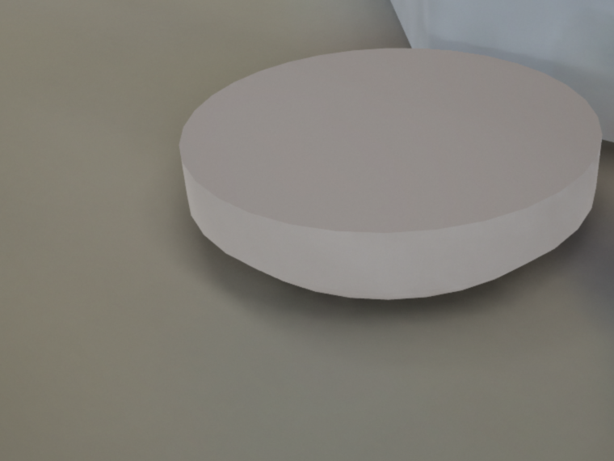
Prompt: Could you estimate how far the pale round disc located at [418, 164] is from the camera?
Response: roughly 5.4 inches

Prompt: distance point [222, 153] and point [456, 258]
Response: roughly 1.8 inches

Prompt: Quick one: depth of point [435, 198]?
Response: roughly 5.0 inches

Prompt: Give me the range from the camera to point [536, 171].
Response: roughly 5.2 inches

Prompt: Work out whether point [456, 258] or point [222, 153] is the more distant one.
Response: point [222, 153]

Prompt: How much is the distance from point [536, 171] to the pale round disc located at [418, 164]?
Response: roughly 0.7 inches

Prompt: I'd like the distance from the camera to point [481, 203].
Response: roughly 4.9 inches

Prompt: the depth at point [344, 61]?
Response: roughly 6.9 inches

